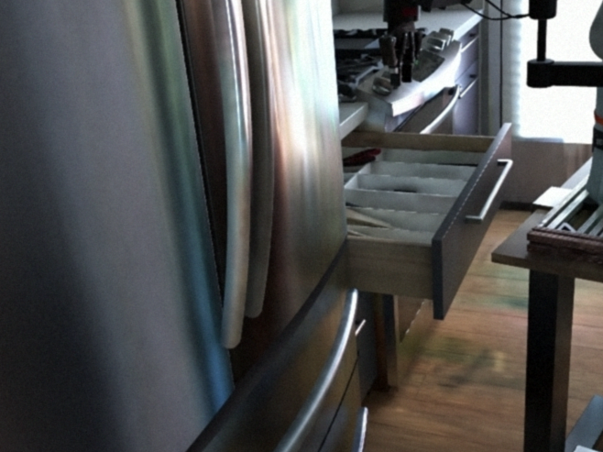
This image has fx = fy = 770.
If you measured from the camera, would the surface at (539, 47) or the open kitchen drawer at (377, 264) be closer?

The surface at (539, 47).

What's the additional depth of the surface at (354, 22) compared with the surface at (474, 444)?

103 centimeters.

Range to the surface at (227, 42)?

70 centimeters.

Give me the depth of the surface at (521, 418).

216 centimeters.

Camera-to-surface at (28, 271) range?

60 centimeters.

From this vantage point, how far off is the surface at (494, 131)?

338 centimeters.

